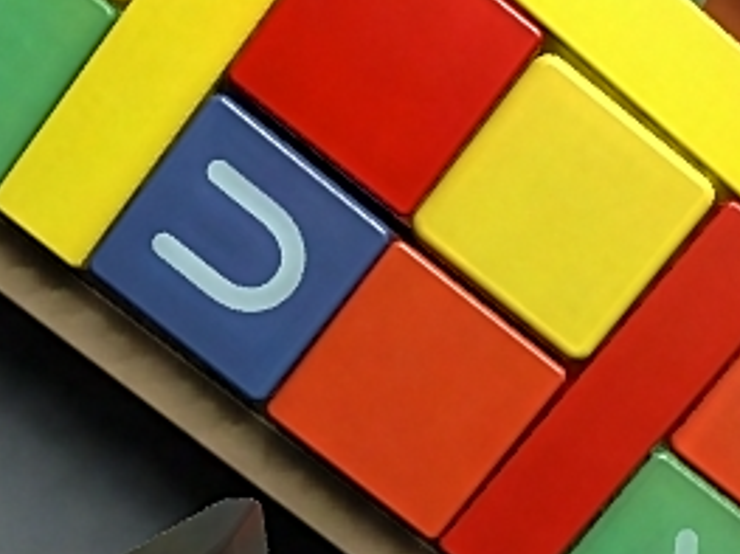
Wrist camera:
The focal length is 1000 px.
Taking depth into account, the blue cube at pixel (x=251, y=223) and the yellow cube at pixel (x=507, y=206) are 33 mm apart.
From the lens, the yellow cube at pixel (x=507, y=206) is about 129 mm away.
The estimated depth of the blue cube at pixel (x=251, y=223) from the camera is 133 mm.
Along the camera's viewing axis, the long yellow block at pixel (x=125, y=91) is 134 mm out.
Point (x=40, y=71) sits 135 mm from the camera.
